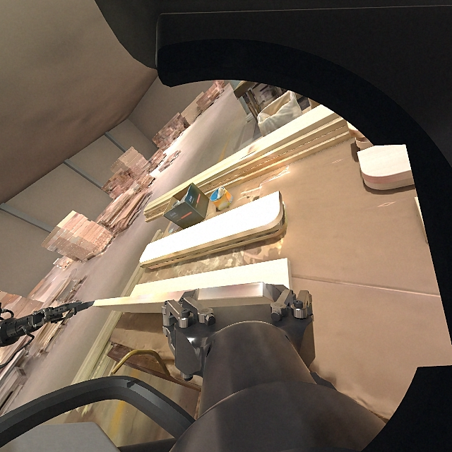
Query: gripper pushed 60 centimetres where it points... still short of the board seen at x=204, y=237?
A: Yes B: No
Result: B: No
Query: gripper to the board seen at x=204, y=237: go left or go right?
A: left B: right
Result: A: left
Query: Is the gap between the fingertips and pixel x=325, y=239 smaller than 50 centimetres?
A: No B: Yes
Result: B: Yes
